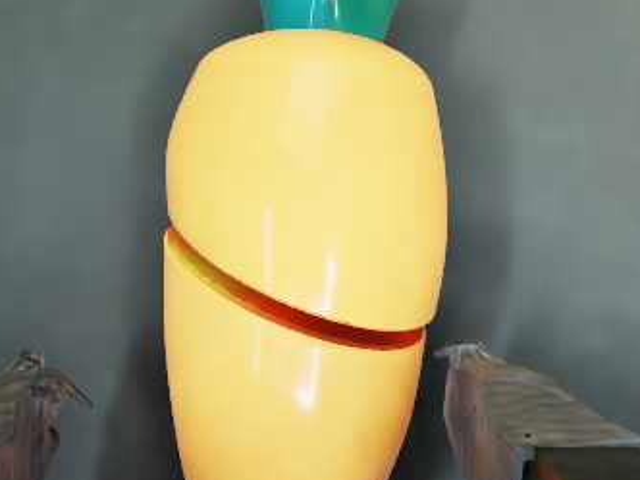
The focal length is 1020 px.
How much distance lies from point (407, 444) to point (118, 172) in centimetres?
5.8

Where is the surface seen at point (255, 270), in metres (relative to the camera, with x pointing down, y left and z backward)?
(0.003, 0.007, -0.116)

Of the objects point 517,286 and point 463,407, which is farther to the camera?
point 517,286

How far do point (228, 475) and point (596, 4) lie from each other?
8.8 centimetres

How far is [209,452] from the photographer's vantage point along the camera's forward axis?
0.393 feet

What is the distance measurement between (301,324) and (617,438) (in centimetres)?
3.7

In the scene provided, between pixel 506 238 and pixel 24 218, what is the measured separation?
0.233ft

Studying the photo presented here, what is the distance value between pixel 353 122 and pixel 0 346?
6.7 cm

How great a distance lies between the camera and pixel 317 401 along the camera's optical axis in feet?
0.379

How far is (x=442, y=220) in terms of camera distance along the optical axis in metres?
0.126

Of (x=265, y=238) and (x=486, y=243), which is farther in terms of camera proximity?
(x=486, y=243)

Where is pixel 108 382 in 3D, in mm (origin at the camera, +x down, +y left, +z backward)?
(21, 31, -149)

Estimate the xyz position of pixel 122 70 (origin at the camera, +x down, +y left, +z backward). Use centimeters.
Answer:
(-2.5, 2.9, -15.2)

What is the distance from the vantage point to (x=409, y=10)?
0.502ft

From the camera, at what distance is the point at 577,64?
0.501 ft

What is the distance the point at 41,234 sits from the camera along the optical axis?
15.0 centimetres

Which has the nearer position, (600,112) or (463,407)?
(463,407)

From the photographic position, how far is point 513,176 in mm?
151

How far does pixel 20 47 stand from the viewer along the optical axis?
0.501 ft

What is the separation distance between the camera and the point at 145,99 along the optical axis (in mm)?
152

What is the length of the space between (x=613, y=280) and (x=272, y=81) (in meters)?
0.063
